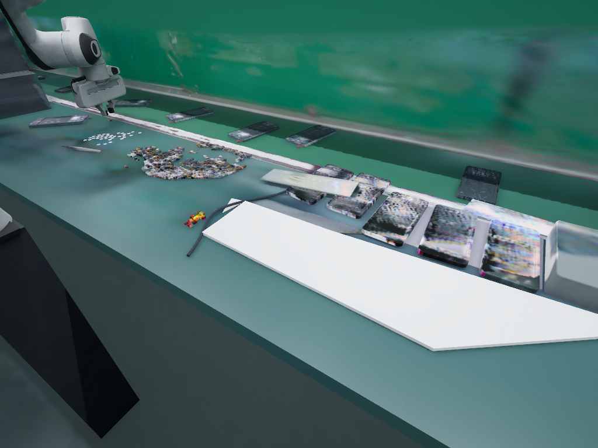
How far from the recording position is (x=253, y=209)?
0.669 m

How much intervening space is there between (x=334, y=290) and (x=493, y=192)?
0.528 metres

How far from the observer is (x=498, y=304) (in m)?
0.463

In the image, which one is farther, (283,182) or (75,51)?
(75,51)

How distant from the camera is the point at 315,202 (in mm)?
697

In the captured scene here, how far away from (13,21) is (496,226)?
1244 mm

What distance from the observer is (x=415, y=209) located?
0.657 metres

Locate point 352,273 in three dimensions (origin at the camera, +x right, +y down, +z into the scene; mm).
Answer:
(88, 82, 517)

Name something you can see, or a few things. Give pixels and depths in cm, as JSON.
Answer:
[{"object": "mottled phone", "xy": [373, 191], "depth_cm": 71.9}, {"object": "pale card", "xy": [331, 186], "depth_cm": 73.0}]

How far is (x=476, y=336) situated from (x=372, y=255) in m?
0.195

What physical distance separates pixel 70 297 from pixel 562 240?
1040 millimetres

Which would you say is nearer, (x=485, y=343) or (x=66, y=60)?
(x=485, y=343)

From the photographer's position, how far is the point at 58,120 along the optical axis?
1.163 m

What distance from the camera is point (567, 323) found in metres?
0.435

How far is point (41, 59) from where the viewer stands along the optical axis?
0.916m

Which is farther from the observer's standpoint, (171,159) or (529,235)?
(171,159)

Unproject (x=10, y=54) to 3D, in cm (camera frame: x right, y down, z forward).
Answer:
(-119.1, -70.0, 130.1)

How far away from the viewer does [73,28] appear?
0.935 meters
